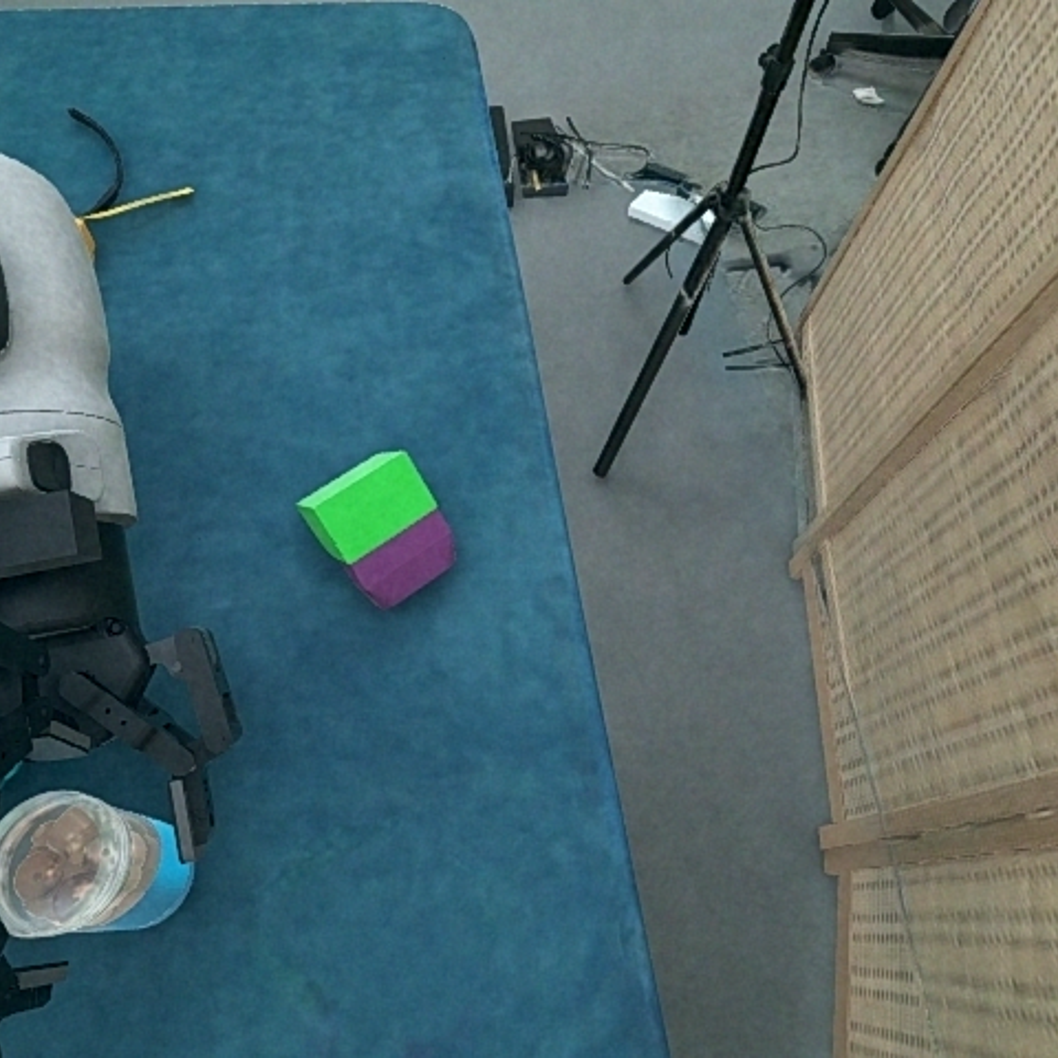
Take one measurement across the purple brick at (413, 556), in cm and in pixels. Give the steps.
Real span ≈ 6.3 cm
Endpoints: (357, 588), (451, 536)
Apparent span = √((451 - 357)² + (588 - 536)²) = 107 px
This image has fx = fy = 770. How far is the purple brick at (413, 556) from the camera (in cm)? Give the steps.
Distance = focal length × real span / apparent span = 770 × 6.3 / 107 = 45.3 cm
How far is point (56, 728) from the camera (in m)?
0.30
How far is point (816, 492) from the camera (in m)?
1.32
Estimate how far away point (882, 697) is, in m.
1.03
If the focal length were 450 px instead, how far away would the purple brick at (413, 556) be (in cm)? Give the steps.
Distance = focal length × real span / apparent span = 450 × 6.3 / 107 = 26.5 cm
